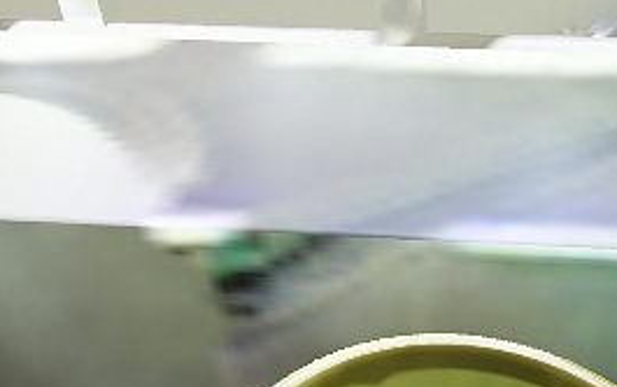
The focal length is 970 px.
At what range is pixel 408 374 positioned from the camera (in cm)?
13.2

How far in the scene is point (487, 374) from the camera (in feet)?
0.425

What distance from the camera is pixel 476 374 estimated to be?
0.130m

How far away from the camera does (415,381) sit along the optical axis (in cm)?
13.2

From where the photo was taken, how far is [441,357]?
130mm
